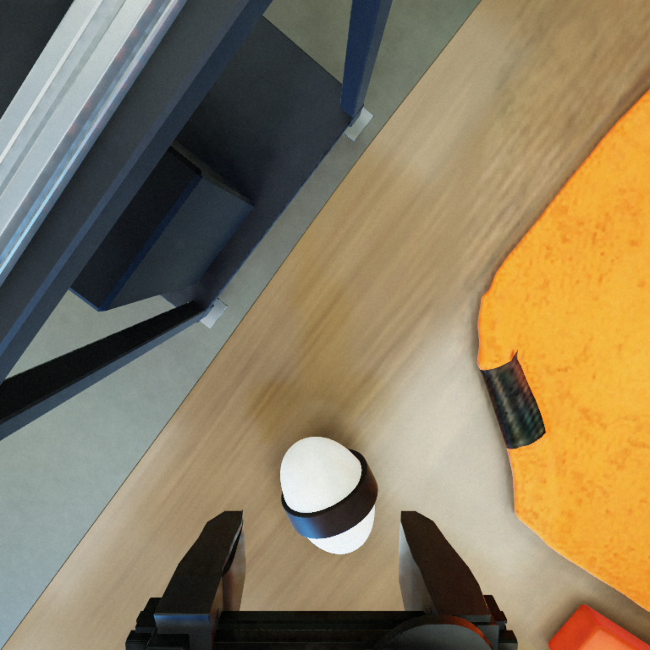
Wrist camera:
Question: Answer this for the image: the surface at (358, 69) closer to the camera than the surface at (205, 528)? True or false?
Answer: False.

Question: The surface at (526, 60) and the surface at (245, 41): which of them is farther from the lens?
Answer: Of the two, the surface at (526, 60) and the surface at (245, 41), the farther is the surface at (245, 41).

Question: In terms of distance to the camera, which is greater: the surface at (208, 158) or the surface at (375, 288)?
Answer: Of the surface at (208, 158) and the surface at (375, 288), the more remote from the camera is the surface at (208, 158).

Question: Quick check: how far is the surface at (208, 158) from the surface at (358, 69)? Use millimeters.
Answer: As the crow flies, the surface at (208, 158) to the surface at (358, 69) is 302 mm.

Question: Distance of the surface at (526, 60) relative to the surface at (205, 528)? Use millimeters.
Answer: The vector from the surface at (205, 528) to the surface at (526, 60) has a length of 212 mm.

